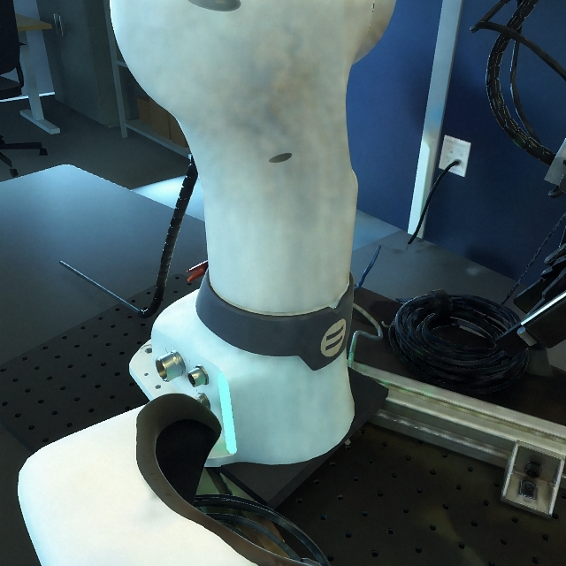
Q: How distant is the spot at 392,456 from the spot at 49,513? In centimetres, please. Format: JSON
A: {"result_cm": 32.2}
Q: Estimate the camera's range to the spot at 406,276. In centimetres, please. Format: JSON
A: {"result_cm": 246.8}
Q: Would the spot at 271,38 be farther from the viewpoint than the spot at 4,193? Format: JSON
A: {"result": false}
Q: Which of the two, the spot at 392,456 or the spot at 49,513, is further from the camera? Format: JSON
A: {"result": "spot at 392,456"}
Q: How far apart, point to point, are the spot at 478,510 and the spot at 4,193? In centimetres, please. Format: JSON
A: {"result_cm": 98.5}
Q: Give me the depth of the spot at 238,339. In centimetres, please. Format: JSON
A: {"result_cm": 40.8}
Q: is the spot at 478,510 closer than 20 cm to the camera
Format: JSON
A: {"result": false}
